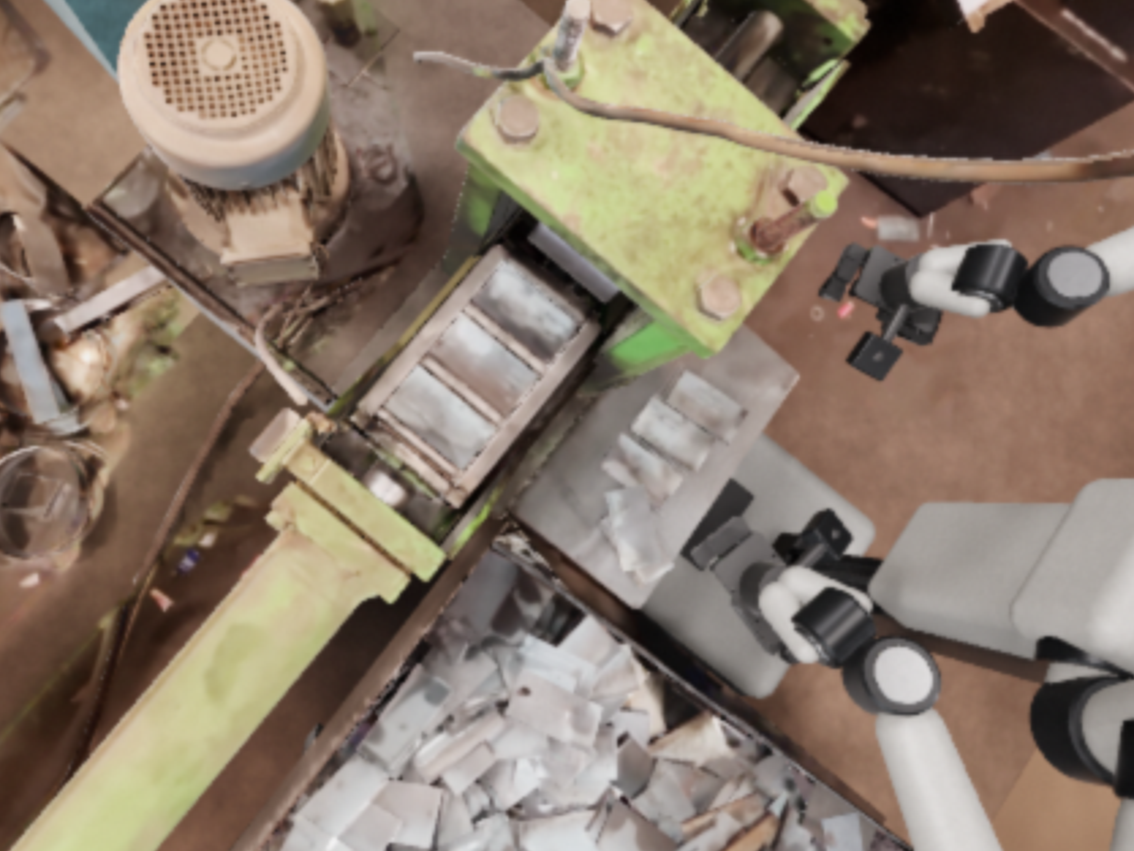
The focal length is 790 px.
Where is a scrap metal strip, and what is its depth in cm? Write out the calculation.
Location: (33, 384)
Edges: (9, 301), (48, 421)
Size in pixels = √((48 - 9)² + (421 - 301)²) = 126 px
Real size ≈ 26.1 cm
Depth = focal length × real size / size in pixels = 790 × 26.1 / 126 = 163.6 cm
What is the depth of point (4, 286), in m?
1.706
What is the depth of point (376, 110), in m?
1.164
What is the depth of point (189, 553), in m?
1.701
